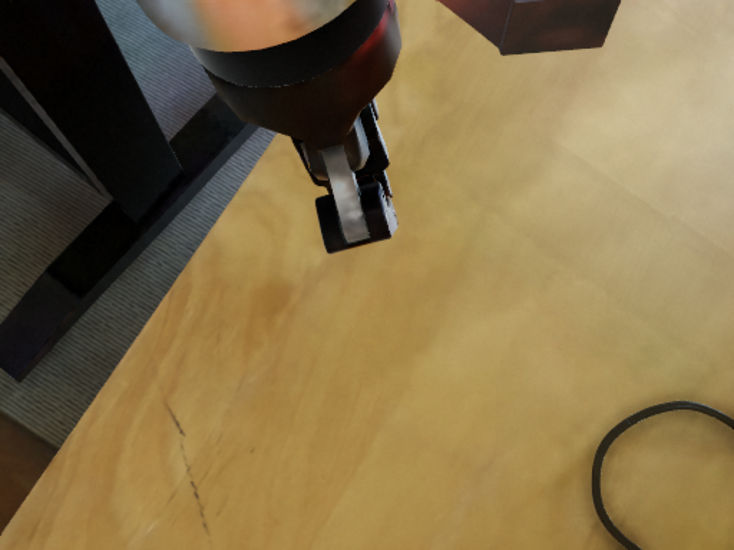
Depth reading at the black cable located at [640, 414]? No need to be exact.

Approx. 17 inches

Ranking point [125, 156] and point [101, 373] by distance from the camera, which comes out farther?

Point [101, 373]

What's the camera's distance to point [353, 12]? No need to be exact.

Approx. 10 inches

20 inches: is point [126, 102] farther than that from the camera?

Yes

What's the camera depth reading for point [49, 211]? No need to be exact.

Approx. 51 inches

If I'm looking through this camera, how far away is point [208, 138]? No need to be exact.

Approx. 47 inches

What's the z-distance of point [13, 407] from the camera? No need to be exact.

Approx. 48 inches

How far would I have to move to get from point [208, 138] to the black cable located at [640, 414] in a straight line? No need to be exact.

Approx. 35 inches

